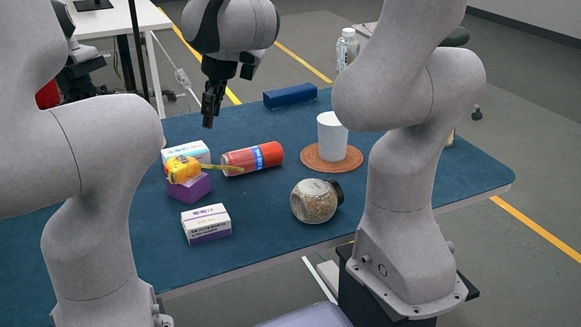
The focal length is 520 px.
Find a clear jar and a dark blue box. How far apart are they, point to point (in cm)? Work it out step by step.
Clear jar: pixel (318, 205), depth: about 103.1 cm
Dark blue box: pixel (303, 97), depth: about 157.3 cm
Offset across the image: about 28.2 cm
Depth offset = 157.3 - 103.1 = 54.2 cm
Straight-line distance = sqrt(offset across the image^2 + depth offset^2) = sqrt(28.2^2 + 54.2^2) = 61.1 cm
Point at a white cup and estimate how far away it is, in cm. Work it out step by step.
Location: (329, 133)
Edge pixels: (331, 111), (334, 161)
Size in the image = sqrt((334 - 331)^2 + (161 - 111)^2) = 50 px
Real size: about 12.4 cm
Distance from the camera = focal length * real size / size in the image = 520 * 12.4 / 50 = 129.0 cm
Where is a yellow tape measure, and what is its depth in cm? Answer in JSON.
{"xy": [175, 172], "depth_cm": 109.6}
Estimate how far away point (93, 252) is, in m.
0.657
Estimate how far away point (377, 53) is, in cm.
72.2
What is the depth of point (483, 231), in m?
2.196
